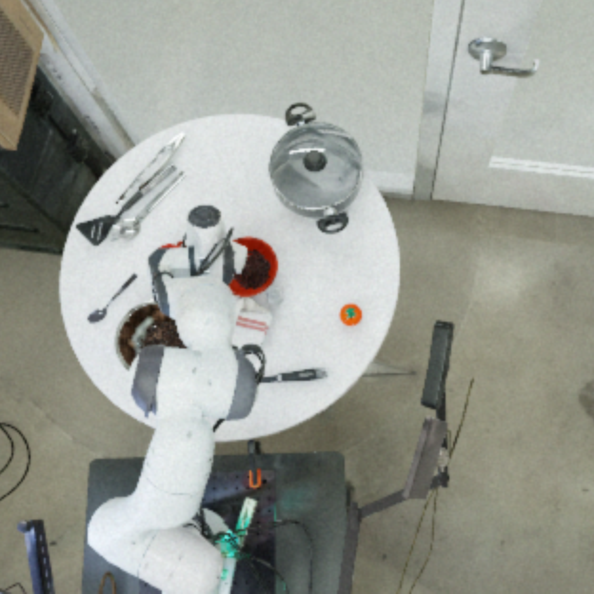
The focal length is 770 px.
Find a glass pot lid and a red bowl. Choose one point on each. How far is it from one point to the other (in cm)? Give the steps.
Glass pot lid: at (301, 178), depth ~ 196.1 cm
Red bowl: at (271, 254), depth ~ 200.1 cm
Gap across the image ~ 20.9 cm
Depth gap = 200.1 - 196.1 = 4.0 cm
Total distance = sqrt(gap across the image**2 + depth gap**2) = sqrt(20.9**2 + 4.0**2) = 21.3 cm
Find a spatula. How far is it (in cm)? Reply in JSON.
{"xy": [160, 178], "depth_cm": 210.3}
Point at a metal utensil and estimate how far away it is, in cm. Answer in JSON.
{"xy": [126, 229], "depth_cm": 208.8}
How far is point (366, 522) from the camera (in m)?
2.537
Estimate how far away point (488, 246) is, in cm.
277.2
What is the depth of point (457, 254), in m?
2.771
